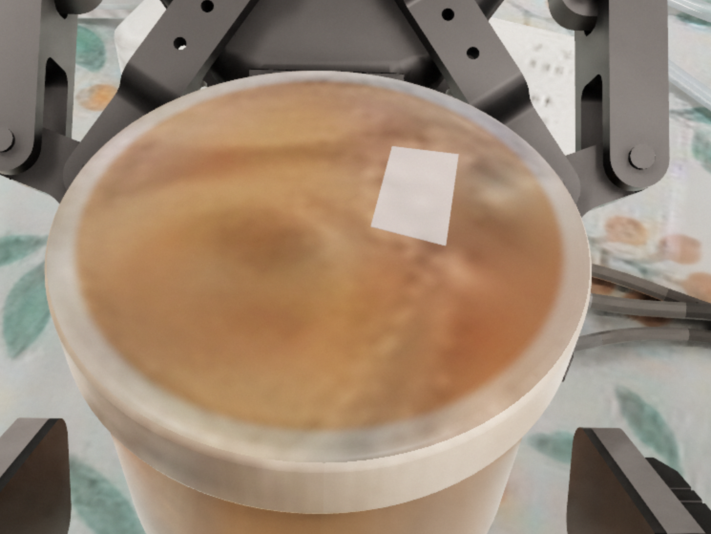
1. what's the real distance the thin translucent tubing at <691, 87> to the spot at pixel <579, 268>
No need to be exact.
33 centimetres.
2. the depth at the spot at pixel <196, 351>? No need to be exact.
12 centimetres.
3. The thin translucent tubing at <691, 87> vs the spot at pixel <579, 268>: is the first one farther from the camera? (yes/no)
Yes.
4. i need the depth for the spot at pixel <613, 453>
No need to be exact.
13 centimetres.
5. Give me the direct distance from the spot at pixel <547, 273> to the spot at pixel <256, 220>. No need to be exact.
4 centimetres.
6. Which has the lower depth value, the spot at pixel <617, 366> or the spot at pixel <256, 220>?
The spot at pixel <256, 220>.
